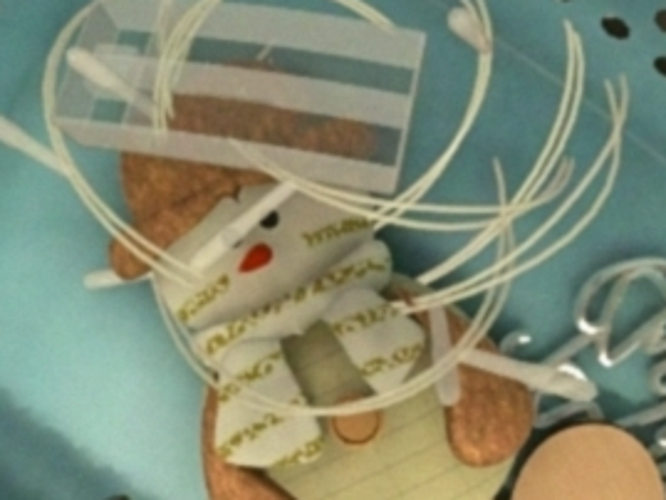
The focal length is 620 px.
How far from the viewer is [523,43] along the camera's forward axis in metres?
0.137

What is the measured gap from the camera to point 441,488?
12.7cm

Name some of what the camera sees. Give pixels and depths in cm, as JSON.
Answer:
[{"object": "white lettering ornament", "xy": [654, 342], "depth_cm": 13.4}, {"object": "clear rectangular box", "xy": [229, 97], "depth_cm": 11.7}]

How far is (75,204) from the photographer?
15.1cm

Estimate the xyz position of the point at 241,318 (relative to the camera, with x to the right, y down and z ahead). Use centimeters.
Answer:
(-1.9, 1.4, 12.9)

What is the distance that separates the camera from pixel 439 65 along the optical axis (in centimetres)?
14.2

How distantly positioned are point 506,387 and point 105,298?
0.100 metres

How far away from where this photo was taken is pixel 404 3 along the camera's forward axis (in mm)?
143

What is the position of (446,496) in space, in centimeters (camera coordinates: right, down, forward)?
(2.5, 5.4, 12.7)

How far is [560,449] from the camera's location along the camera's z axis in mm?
133

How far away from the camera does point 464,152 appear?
0.142 meters

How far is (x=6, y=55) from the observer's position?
0.445 ft
